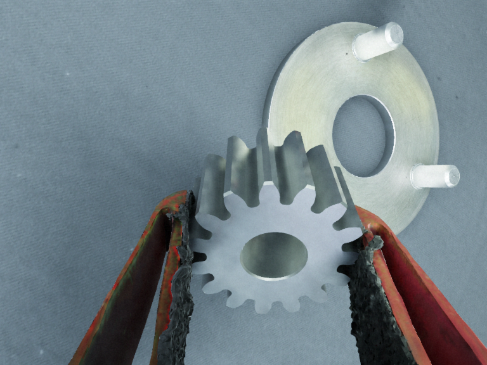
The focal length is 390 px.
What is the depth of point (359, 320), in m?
0.084
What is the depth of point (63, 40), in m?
0.167
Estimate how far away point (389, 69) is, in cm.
24.4
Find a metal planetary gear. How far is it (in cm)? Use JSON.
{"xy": [247, 214], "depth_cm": 8.2}
